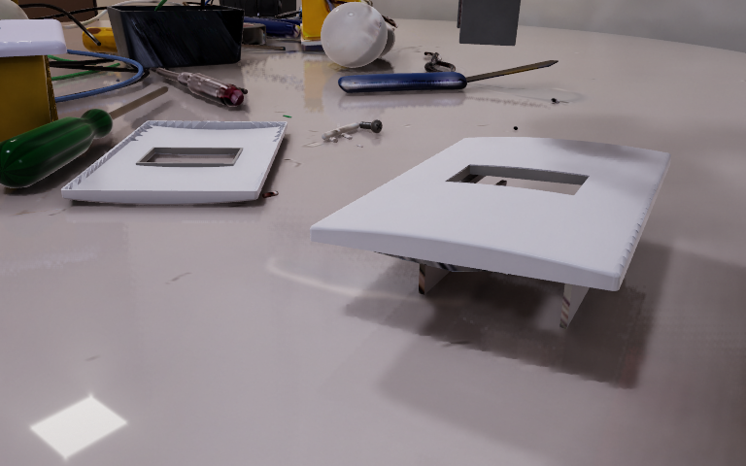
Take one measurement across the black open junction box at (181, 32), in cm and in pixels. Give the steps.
Actual size ≈ 11.2 cm
Opposite edges: (113, 37), (242, 29)
Size in the image = √((242 - 113)² + (37 - 29)²) = 129 px
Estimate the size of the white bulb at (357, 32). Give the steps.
Actual size ≈ 5.8 cm
Opposite edges: (331, 60), (378, 12)
Size in the image = √((378 - 331)² + (60 - 12)²) = 67 px
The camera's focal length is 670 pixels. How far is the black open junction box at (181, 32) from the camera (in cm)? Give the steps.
Depth = focal length · actual size / size in the image = 670 · 11.2 / 129 = 58.2 cm
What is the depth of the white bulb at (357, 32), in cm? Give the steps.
Depth = focal length · actual size / size in the image = 670 · 5.8 / 67 = 58.0 cm
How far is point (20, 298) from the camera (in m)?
0.202
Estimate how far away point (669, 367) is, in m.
0.171
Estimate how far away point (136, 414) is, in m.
0.152
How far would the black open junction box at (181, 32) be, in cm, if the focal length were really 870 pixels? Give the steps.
Depth = focal length · actual size / size in the image = 870 · 11.2 / 129 = 75.5 cm
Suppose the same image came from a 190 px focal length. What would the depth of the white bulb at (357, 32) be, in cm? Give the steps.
Depth = focal length · actual size / size in the image = 190 · 5.8 / 67 = 16.4 cm
